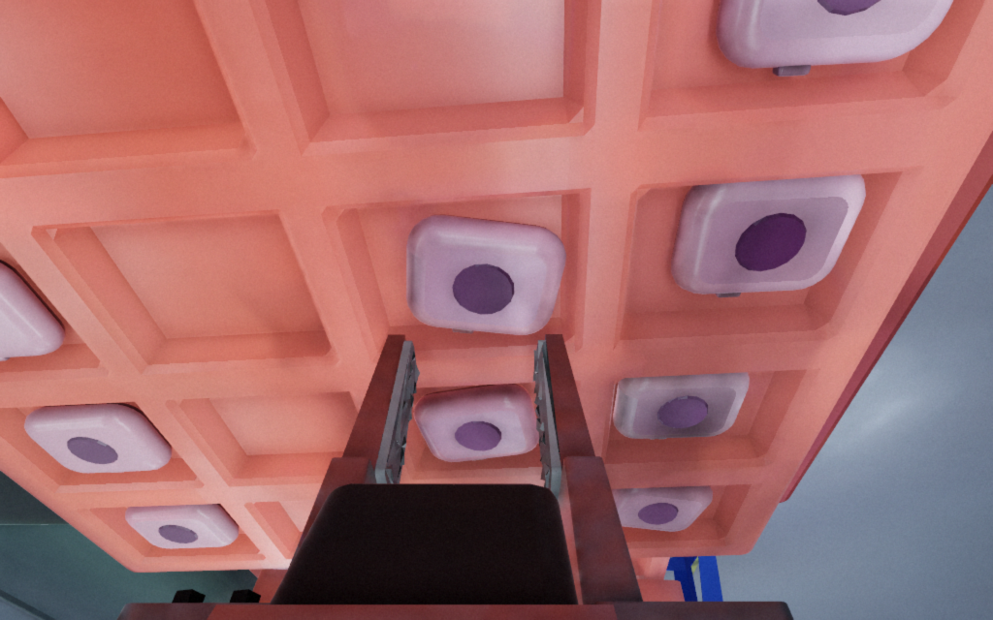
Distance from the claw tips to the point at (x=68, y=2) is estimated at 12 cm.
Distance from the claw tips to the point at (x=24, y=475) is estimated at 21 cm.
Distance from the claw tips to the point at (x=101, y=92) is estimated at 11 cm.
